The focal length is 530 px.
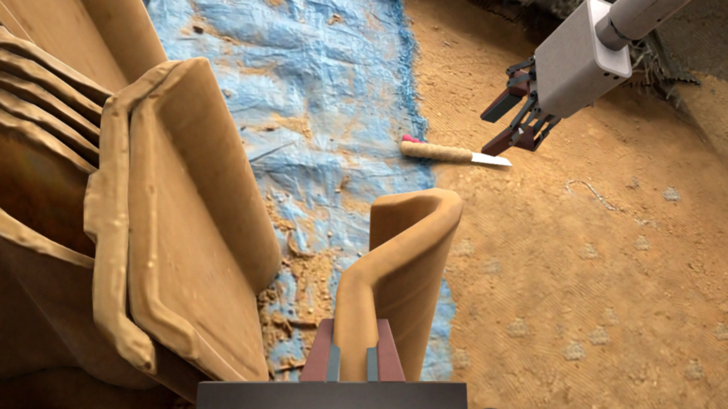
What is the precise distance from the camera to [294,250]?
62.7 cm

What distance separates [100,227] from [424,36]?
684 mm

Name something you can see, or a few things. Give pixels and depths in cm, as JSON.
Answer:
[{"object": "trimming knife", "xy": [447, 153], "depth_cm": 72.1}, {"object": "clay tile", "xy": [231, 252], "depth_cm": 49.4}]

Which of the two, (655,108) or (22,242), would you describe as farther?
(655,108)

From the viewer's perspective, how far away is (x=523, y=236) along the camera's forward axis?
27.25 inches

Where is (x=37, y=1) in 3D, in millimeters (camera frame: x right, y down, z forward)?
(-256, -159, 416)

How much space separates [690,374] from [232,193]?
580 mm

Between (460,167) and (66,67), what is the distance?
507mm

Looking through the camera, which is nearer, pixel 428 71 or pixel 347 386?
pixel 347 386

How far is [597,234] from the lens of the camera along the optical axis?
2.347 ft

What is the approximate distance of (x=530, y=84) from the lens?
1.911ft

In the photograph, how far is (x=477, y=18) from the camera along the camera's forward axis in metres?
0.890

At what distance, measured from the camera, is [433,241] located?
7.36 inches

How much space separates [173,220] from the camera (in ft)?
1.039

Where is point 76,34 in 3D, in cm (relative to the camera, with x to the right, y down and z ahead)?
(-26.4, -15.6, 48.8)

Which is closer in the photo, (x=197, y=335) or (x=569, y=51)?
(x=197, y=335)

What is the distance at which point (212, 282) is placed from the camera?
40.2 centimetres

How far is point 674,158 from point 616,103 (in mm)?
124
